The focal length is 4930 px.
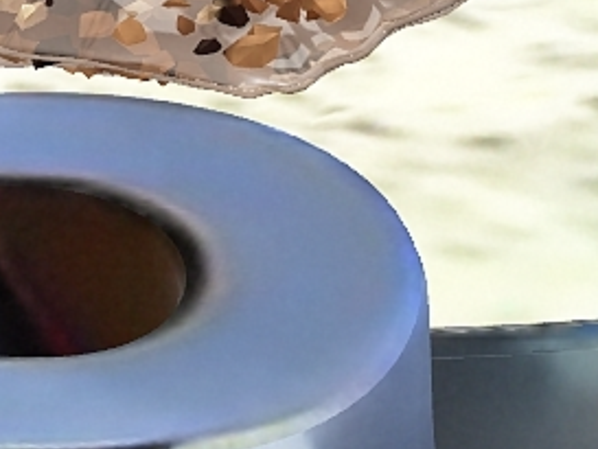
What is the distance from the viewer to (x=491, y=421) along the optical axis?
79.9 centimetres

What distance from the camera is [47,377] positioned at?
2.253ft

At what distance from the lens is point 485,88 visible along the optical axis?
0.861m

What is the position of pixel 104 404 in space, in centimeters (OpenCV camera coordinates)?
(-2.7, 2.5, 68.0)

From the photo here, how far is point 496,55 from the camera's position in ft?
2.852

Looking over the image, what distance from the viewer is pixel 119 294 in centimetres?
74.1

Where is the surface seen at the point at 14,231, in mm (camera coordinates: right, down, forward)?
(-43, 1, 744)

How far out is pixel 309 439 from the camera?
0.676m

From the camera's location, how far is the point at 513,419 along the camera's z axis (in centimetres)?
80.0

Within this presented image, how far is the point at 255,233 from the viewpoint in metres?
0.727

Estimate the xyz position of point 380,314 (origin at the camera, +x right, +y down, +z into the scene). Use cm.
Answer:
(1.2, 1.3, 70.5)

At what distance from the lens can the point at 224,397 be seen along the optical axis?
2.241 ft
